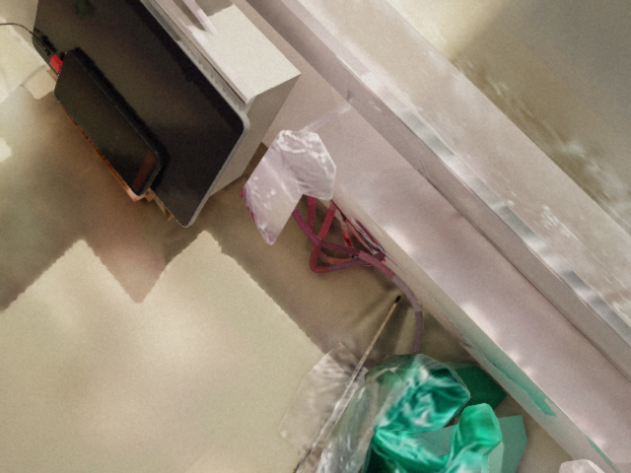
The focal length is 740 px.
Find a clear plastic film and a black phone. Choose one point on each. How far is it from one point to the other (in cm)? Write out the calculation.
Clear plastic film: at (316, 394), depth ≈ 84.8 cm
Black phone: at (99, 110), depth ≈ 80.9 cm
Offset in the image plane ≈ 39.6 cm
Depth offset = 84.8 - 80.9 = 3.9 cm
Straight-line distance = √(offset in the image plane² + depth offset²) = √(39.6² + 3.9²) = 39.8 cm
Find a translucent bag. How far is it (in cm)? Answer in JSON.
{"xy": [292, 152], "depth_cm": 71.4}
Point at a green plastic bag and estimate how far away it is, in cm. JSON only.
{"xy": [398, 447], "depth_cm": 74.3}
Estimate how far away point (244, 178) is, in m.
0.894
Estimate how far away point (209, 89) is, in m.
0.686
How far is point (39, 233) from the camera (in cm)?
87.3
